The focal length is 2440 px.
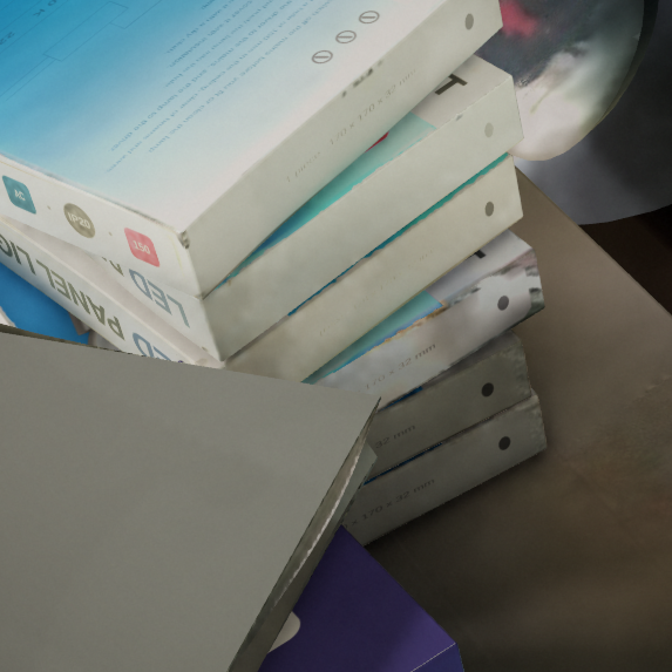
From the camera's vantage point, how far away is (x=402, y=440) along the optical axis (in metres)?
0.916

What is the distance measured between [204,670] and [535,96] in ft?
2.888

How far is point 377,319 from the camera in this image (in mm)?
886

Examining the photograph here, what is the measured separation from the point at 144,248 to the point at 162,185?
22mm

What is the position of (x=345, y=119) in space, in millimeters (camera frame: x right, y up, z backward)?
(3, 75, -844)

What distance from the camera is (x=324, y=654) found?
70.1 centimetres

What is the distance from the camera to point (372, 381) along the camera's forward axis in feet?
2.918

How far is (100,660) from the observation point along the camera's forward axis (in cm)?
68.1

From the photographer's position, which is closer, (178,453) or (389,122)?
(178,453)

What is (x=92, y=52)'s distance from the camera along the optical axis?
880 millimetres

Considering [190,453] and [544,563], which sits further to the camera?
[544,563]

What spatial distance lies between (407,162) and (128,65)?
10.6cm

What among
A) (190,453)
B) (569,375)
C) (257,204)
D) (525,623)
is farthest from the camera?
(569,375)

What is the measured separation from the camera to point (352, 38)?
0.859 metres

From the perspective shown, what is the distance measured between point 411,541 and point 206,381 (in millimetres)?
207

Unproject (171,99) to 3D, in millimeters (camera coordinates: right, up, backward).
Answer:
(-57, 83, -852)

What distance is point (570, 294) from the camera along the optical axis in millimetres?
1023

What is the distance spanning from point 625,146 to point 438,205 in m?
0.792

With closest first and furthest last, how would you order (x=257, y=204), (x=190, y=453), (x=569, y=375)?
(x=190, y=453) < (x=257, y=204) < (x=569, y=375)

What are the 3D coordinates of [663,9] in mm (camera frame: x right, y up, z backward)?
(225, 225, -1675)

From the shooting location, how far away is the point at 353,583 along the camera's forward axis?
0.719 m

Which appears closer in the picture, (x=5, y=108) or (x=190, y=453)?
(x=190, y=453)

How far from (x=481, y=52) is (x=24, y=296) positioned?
689mm
